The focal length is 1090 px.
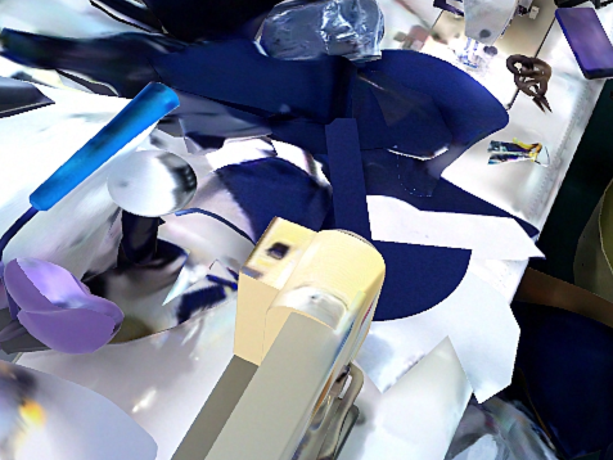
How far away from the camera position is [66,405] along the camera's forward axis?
129.2 cm

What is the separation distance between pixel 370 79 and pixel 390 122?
10.2 centimetres

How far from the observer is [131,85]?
5.474ft

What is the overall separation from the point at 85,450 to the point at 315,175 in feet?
1.795

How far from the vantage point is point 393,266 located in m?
1.531

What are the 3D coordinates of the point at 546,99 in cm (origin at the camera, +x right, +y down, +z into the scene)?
(39.6, -21.5, 178.1)

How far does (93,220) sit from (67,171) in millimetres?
124

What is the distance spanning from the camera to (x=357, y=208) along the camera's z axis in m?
1.579

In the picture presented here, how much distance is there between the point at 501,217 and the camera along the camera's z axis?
1.621m

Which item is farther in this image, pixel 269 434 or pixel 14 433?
pixel 14 433

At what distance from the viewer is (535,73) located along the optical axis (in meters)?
1.804

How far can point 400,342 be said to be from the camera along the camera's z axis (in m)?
1.474

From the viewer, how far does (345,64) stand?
5.680 ft

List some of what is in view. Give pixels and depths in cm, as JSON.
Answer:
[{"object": "navy strip", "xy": [347, 152], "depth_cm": 164.1}, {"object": "phone", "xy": [591, 55], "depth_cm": 185.2}]

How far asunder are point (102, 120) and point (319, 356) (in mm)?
450

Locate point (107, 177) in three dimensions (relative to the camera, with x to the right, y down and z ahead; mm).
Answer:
(-255, -67, 1399)

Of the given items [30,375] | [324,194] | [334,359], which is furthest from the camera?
[324,194]
